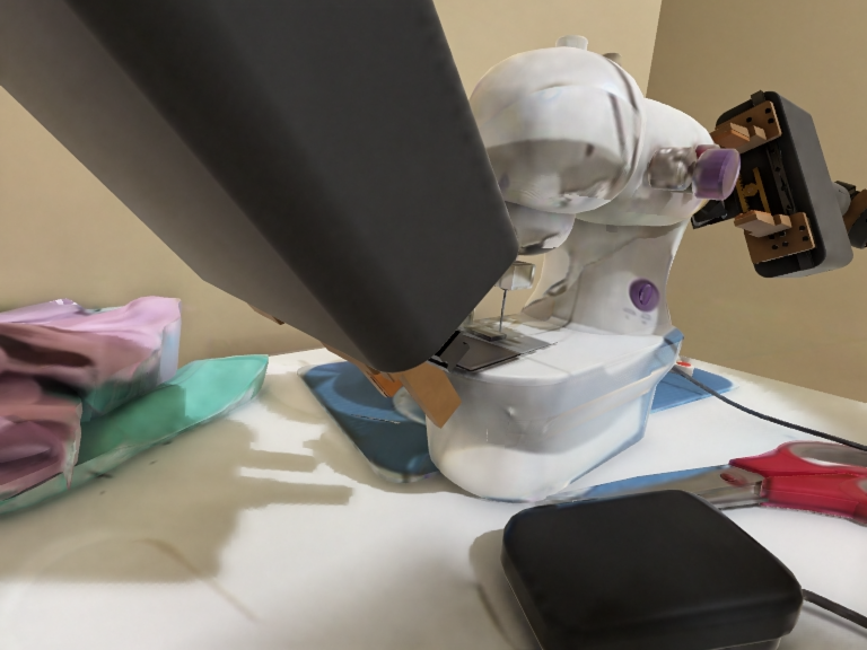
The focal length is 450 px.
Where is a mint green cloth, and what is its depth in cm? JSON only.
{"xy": [121, 440], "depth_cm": 23.1}
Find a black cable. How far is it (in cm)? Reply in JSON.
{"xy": [851, 614], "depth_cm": 15.6}
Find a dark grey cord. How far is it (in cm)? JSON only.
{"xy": [798, 427], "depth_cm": 30.8}
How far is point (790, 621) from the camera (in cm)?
14.3
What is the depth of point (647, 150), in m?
0.198
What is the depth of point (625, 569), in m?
0.156
